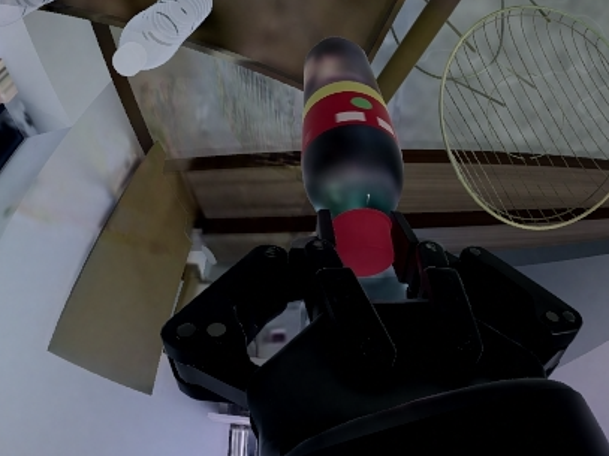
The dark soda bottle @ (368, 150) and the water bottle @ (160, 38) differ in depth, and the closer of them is the dark soda bottle.
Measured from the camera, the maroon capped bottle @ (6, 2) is 17.3 centimeters away.
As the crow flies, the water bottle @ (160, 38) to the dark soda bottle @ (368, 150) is 23.6 centimeters.
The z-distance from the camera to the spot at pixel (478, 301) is 12.6 centimeters.
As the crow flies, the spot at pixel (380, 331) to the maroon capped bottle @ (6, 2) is 43.6 centimeters.
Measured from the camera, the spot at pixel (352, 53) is 23.6 centimeters away.
